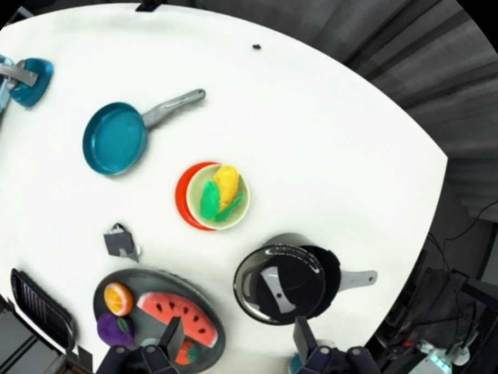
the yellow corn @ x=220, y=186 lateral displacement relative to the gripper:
Left by 2.3 centimeters.
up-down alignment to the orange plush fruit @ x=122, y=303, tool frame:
Down by 7.2 centimeters.
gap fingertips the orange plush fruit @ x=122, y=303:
23.0 centimeters.
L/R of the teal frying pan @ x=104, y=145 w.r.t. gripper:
Left.
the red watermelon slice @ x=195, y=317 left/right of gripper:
Left.
